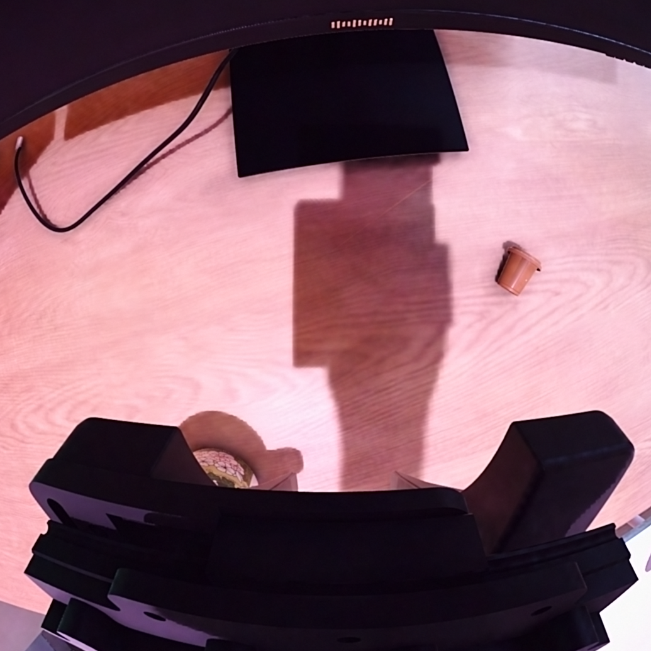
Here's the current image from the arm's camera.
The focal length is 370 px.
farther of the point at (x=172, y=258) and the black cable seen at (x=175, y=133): The point at (x=172, y=258)
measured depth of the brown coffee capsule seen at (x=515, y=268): 240 mm
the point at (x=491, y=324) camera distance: 264 mm
